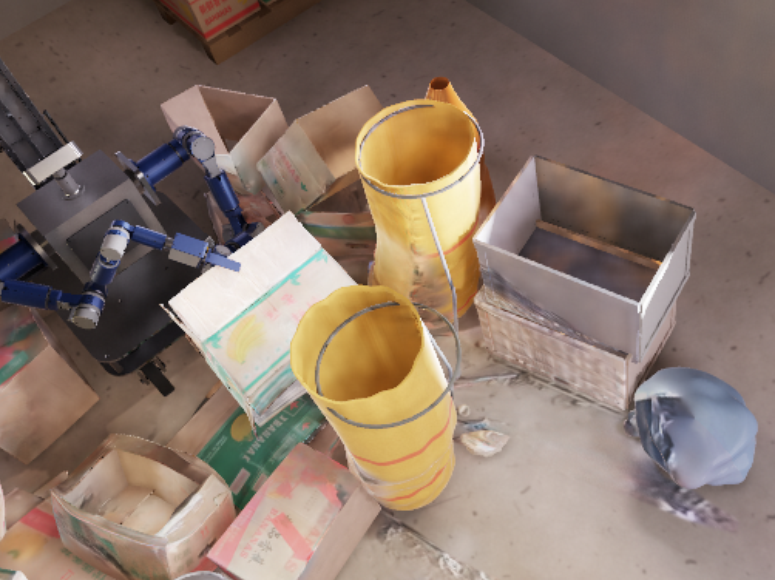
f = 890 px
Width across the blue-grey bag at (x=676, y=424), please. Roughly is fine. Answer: 35 centimetres
